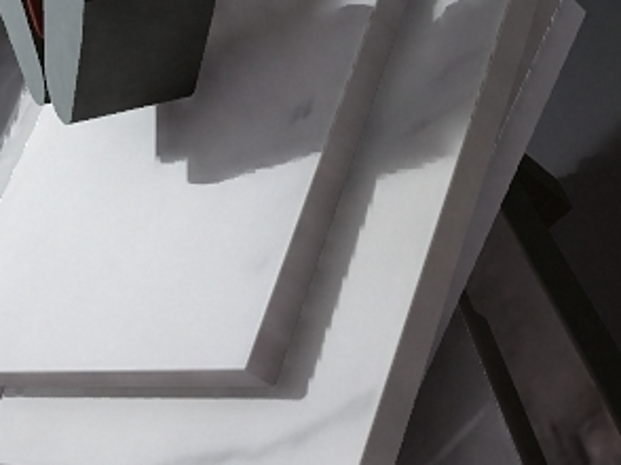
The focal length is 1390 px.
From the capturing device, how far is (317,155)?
12.59 inches

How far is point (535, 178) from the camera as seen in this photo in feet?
4.768

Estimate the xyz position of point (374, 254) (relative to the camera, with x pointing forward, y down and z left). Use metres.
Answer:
(0.303, 0.005, -0.014)

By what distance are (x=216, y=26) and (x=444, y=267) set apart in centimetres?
12.8

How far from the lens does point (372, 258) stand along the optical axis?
0.303 meters

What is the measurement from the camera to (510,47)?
1.019 feet

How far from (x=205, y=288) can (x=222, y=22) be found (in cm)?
9.3

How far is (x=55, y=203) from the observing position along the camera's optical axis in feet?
1.332

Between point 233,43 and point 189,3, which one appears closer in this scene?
point 189,3

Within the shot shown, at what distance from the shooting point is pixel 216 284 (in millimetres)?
324

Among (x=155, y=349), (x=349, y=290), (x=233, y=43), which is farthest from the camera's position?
(x=233, y=43)

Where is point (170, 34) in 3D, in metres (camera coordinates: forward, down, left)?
(0.347, -0.049, 0.035)

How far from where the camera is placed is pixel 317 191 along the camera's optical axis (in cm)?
31.7

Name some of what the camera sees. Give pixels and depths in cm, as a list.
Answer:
- white tile (108,222): 37.7 cm

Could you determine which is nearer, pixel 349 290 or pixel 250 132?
pixel 349 290

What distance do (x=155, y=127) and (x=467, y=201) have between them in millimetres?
117

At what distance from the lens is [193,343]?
1.048ft

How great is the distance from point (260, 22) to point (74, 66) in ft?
0.177
